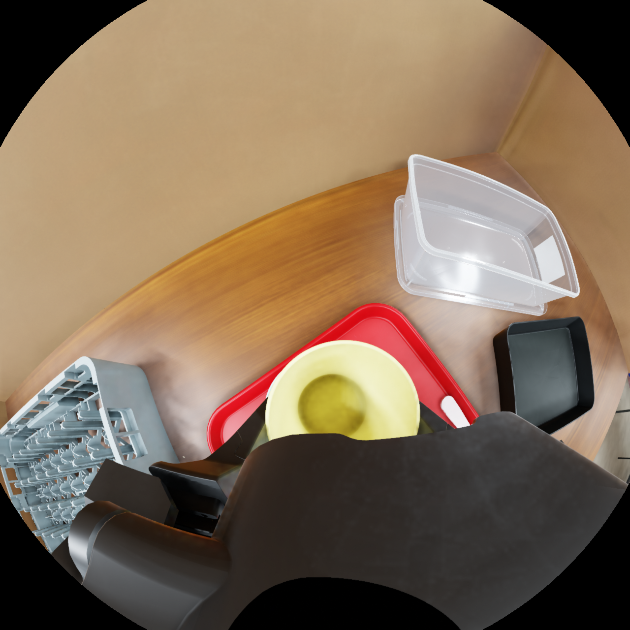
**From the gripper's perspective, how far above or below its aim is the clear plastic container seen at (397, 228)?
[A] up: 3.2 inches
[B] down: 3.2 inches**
[A] up: 3.2 inches

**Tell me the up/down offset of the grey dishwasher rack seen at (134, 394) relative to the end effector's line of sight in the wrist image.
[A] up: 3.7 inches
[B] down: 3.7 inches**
[B] down: 3.7 inches

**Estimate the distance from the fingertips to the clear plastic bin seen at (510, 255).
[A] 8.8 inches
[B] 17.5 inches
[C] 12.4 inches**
[B] 17.5 inches

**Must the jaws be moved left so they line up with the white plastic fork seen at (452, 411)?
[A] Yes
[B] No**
[B] No

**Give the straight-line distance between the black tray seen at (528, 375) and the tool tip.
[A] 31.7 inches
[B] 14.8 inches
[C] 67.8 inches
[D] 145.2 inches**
[B] 14.8 inches

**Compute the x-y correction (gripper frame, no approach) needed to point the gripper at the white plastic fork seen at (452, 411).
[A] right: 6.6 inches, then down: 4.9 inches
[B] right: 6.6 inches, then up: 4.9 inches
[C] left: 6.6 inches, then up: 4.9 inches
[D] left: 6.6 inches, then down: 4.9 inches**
[A] right: 6.6 inches, then down: 4.9 inches

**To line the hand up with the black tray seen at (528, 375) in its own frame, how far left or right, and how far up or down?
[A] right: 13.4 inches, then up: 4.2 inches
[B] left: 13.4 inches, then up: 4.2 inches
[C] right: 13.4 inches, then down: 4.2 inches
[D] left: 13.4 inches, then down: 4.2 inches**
[C] right: 13.4 inches, then down: 4.2 inches

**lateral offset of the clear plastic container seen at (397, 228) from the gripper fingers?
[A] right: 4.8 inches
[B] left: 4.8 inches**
[A] right: 4.8 inches

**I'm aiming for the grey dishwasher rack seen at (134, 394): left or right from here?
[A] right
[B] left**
[B] left

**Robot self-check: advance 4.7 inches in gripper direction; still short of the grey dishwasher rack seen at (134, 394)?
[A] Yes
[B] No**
[B] No

